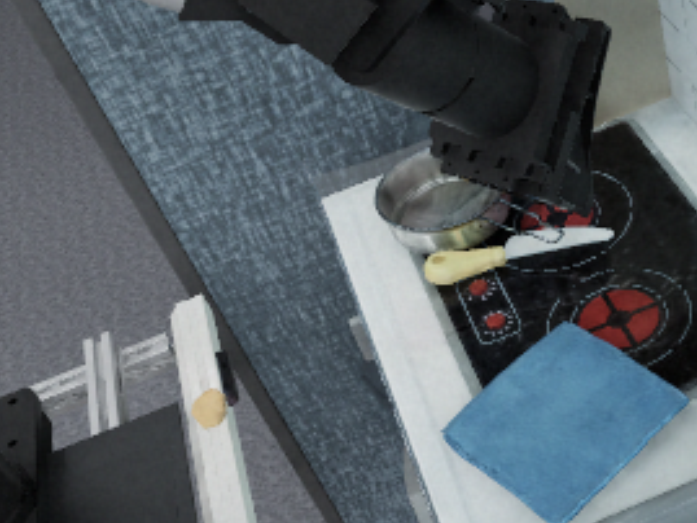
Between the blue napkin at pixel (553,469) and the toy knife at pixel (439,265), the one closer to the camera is the blue napkin.
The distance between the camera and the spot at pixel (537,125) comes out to 0.582 meters.
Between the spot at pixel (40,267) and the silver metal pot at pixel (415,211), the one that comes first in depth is the silver metal pot at pixel (415,211).
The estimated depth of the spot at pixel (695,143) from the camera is 0.786 meters.
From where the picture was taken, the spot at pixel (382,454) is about 1.184 meters away.
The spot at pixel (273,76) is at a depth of 0.901 meters.
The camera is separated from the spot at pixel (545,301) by 0.711 meters.
